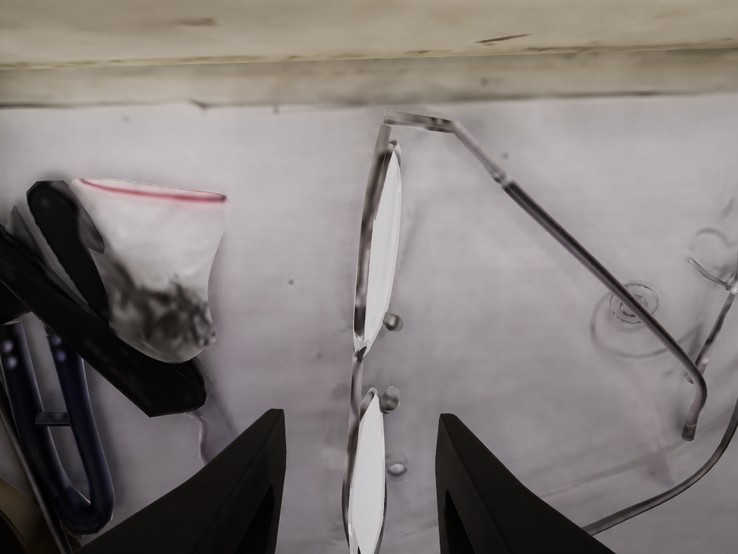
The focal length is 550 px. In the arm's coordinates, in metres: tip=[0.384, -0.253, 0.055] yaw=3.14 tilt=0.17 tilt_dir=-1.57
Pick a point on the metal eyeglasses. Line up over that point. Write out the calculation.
Metal eyeglasses: at (357, 505)
Where the gripper would land: (365, 335)
Gap right in the picture ≈ 0.000 m
Gap up in the picture ≈ -0.032 m
Picture right, in the arm's axes = (cos(yaw), sin(yaw)) = (cos(3.14), sin(3.14)) = (-1.000, 0.002)
Picture up, in the arm's axes = (-sin(yaw), cos(yaw)) = (-0.002, -1.000)
Move = gap right × picture right + gap up × picture up = 0.000 × (-1.000, 0.002) + (-0.032) × (-0.002, -1.000) = (0.000, 0.032) m
Target = tip + move = (0.384, -0.253) + (0.000, 0.032) = (0.384, -0.221) m
Length of the move = √(0.000² + 0.032²) = 0.032 m
Already lined up (within 0.02 m)? 0.032 ≥ 0.02, so no
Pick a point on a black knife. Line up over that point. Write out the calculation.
Black knife: at (62, 225)
Where the gripper would land: (365, 335)
Gap right in the picture ≈ -0.084 m
Gap up in the picture ≈ 0.033 m
Picture right, in the arm's axes = (cos(yaw), sin(yaw)) = (cos(3.14), sin(3.14)) = (-1.000, 0.002)
Picture up, in the arm's axes = (-sin(yaw), cos(yaw)) = (-0.002, -1.000)
Move = gap right × picture right + gap up × picture up = -0.084 × (-1.000, 0.002) + 0.033 × (-0.002, -1.000) = (0.084, -0.033) m
Target = tip + move = (0.384, -0.253) + (0.084, -0.033) = (0.468, -0.286) m
Length of the move = √(0.084² + (-0.033)²) = 0.090 m
Already lined up (within 0.02 m)? 0.090 ≥ 0.02, so no
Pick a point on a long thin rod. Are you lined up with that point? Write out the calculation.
Long thin rod: at (65, 547)
Where the gripper would land: (365, 335)
Gap right in the picture ≈ -0.092 m
Gap up in the picture ≈ -0.069 m
Picture right, in the arm's axes = (cos(yaw), sin(yaw)) = (cos(3.14), sin(3.14)) = (-1.000, 0.002)
Picture up, in the arm's axes = (-sin(yaw), cos(yaw)) = (-0.002, -1.000)
Move = gap right × picture right + gap up × picture up = -0.092 × (-1.000, 0.002) + (-0.069) × (-0.002, -1.000) = (0.092, 0.069) m
Target = tip + move = (0.384, -0.253) + (0.092, 0.069) = (0.476, -0.184) m
Length of the move = √(0.092² + 0.069²) = 0.115 m
Lined up (within 0.02 m)? 0.115 ≥ 0.02, so no
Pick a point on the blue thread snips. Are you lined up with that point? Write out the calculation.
Blue thread snips: at (13, 369)
Where the gripper would land: (365, 335)
Gap right in the picture ≈ -0.102 m
Gap up in the picture ≈ -0.010 m
Picture right, in the arm's axes = (cos(yaw), sin(yaw)) = (cos(3.14), sin(3.14)) = (-1.000, 0.002)
Picture up, in the arm's axes = (-sin(yaw), cos(yaw)) = (-0.002, -1.000)
Move = gap right × picture right + gap up × picture up = -0.102 × (-1.000, 0.002) + (-0.010) × (-0.002, -1.000) = (0.102, 0.010) m
Target = tip + move = (0.384, -0.253) + (0.102, 0.010) = (0.486, -0.243) m
Length of the move = √(0.102² + 0.010²) = 0.102 m
Lined up (within 0.02 m)? 0.102 ≥ 0.02, so no
